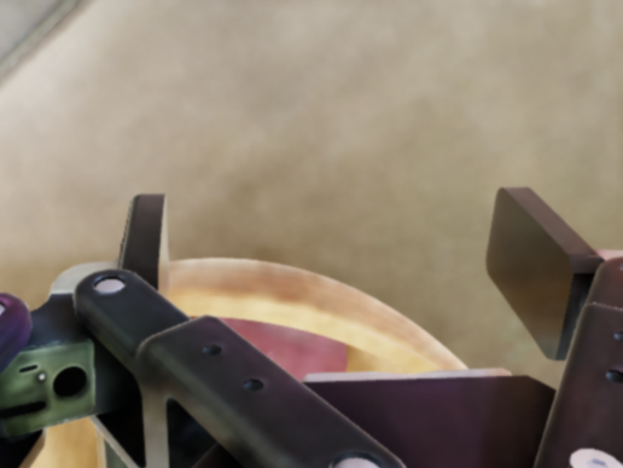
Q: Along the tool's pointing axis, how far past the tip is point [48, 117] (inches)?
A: 7.5 in.
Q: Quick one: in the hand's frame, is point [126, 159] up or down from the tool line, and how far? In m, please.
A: Down: 0.056 m.
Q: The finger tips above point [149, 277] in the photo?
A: Yes.
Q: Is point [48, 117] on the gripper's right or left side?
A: Left.
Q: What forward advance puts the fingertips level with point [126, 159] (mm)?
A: 186 mm.
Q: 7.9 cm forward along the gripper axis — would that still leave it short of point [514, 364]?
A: Yes.
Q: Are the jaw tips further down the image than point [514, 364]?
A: No.
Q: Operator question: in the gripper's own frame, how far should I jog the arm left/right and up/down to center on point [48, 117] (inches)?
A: Left: 4.1 in; down: 1.4 in.
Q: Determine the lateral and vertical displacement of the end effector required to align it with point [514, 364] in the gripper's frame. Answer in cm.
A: Right: 14.9 cm; down: 18.6 cm.
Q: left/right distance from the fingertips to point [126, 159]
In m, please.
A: Left: 0.068 m.
